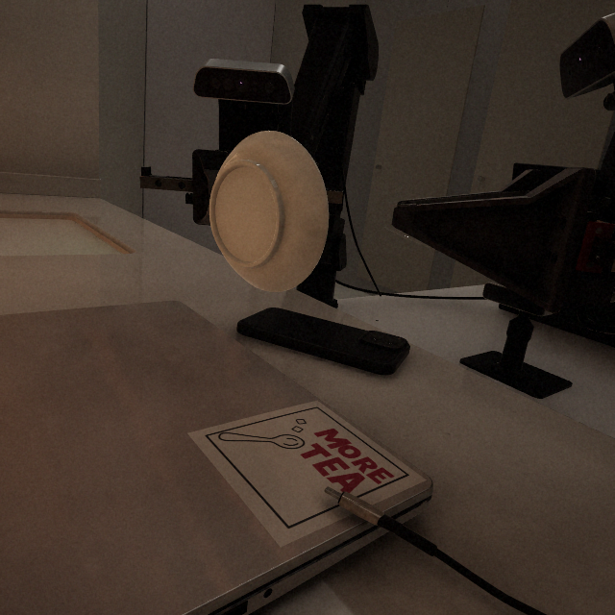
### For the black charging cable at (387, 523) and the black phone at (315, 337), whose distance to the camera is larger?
The black phone.

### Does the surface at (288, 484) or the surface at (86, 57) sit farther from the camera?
The surface at (86, 57), it's more distant.

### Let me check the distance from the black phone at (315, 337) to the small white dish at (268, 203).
roughly 20 centimetres

